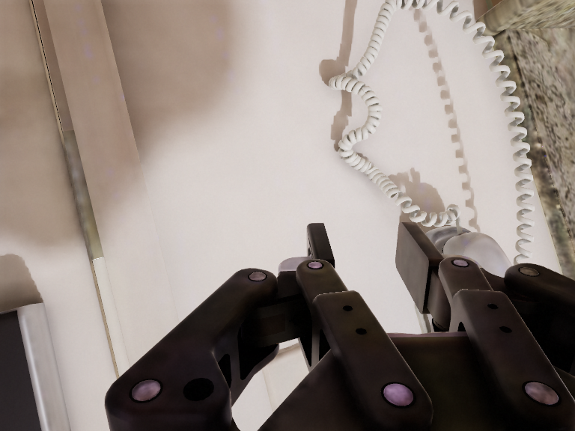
### From this vantage point, how far off is the white coiled telephone cable at pixel x=350, y=156?
0.351 meters

### Which sits further from the lens, the surface at x=24, y=6 or the surface at x=513, y=387?
the surface at x=24, y=6

### please estimate depth for the surface at x=262, y=82
0.333 meters

### Tell me the distance between the surface at x=262, y=82 and the white coiled telephone cable at pixel x=350, y=156.
0.099 meters

### Which of the two, the surface at x=169, y=1 or the surface at x=4, y=179, is further from the camera?
the surface at x=169, y=1

### How far back from the lens is the surface at x=138, y=50?
0.296 meters

### Estimate the distance between the camera and the surface at x=478, y=116.
0.433 meters

